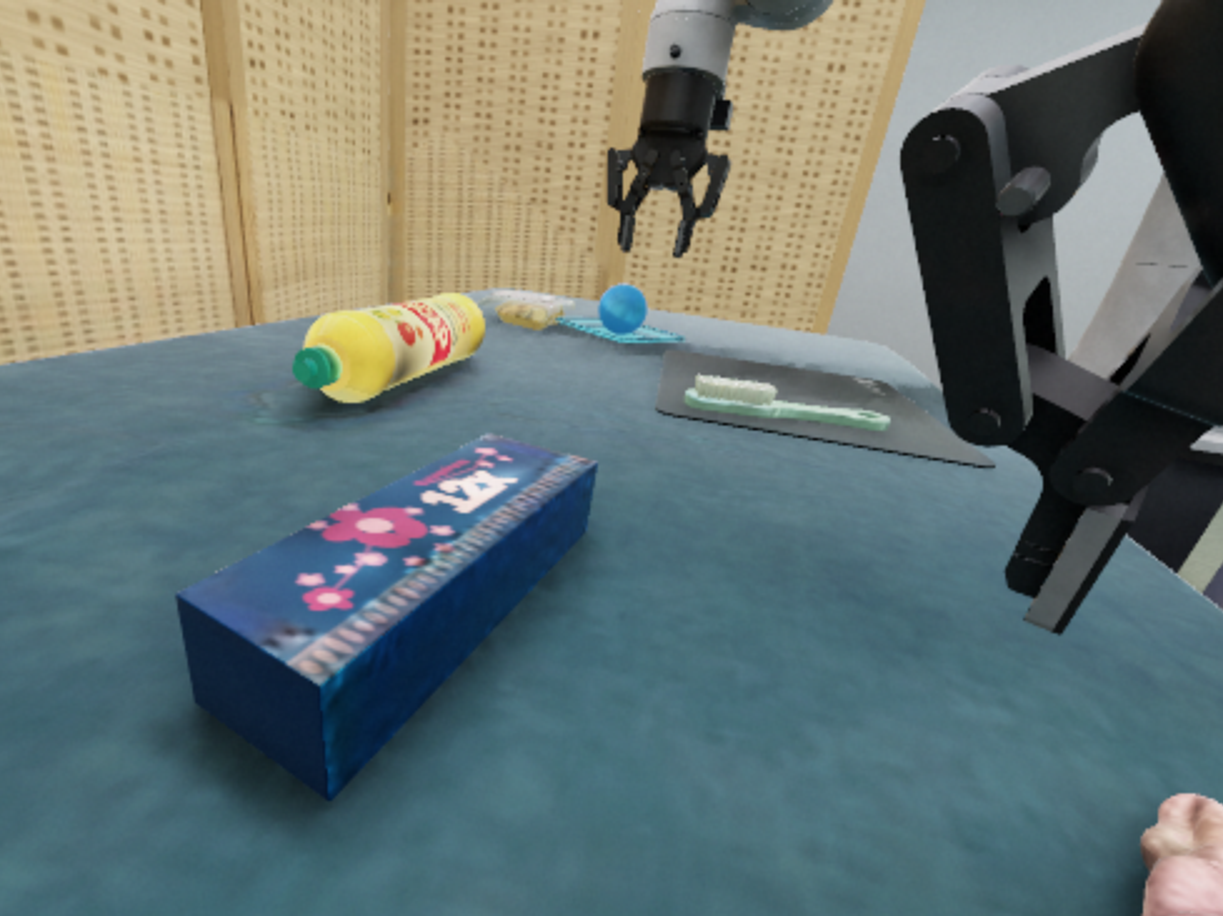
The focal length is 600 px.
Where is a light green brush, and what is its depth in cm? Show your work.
Pixel: (696, 396)
Opposite edges: (687, 390), (887, 417)
Size in pixels = sqrt((887 - 687)^2 + (417 - 390)^2) = 202 px
Real size ≈ 16.2 cm
Depth = focal length * real size / size in pixels = 600 * 16.2 / 202 = 48.1 cm
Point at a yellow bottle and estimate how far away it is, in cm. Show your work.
Pixel: (406, 346)
Opposite edges: (385, 305), (410, 379)
Size in pixels = sqrt((410 - 385)^2 + (379 - 305)^2) = 78 px
Real size ≈ 5.3 cm
Depth = focal length * real size / size in pixels = 600 * 5.3 / 78 = 40.8 cm
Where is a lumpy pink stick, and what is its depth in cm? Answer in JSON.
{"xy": [1199, 884], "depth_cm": 12.0}
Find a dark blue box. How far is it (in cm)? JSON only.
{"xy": [476, 531], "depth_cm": 18.8}
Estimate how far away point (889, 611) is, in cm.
23.9
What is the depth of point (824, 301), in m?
1.266
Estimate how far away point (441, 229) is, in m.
1.240
